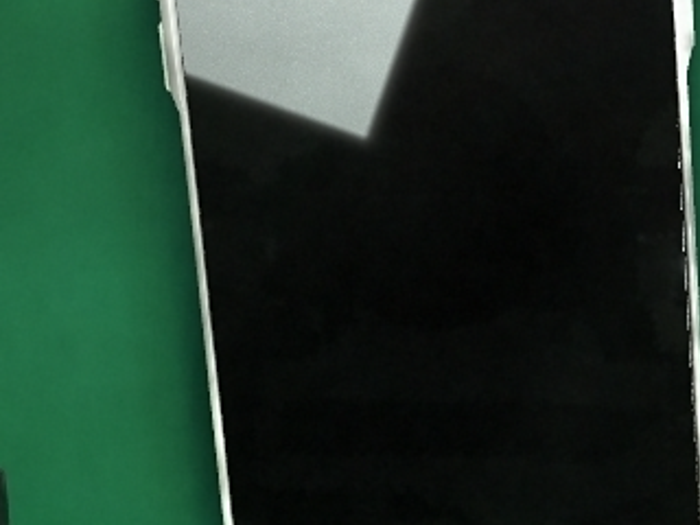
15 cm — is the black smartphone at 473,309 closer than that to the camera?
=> No.
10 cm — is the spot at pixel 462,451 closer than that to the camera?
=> No.
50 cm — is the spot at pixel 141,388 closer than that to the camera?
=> Yes.
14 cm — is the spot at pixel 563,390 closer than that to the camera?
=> No.
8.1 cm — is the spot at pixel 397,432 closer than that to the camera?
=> No.
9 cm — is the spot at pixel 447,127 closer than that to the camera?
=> No.
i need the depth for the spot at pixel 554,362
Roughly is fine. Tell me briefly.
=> It's roughly 20 cm from the lens.
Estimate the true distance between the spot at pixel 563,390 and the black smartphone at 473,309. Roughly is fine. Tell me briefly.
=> About 2 cm.
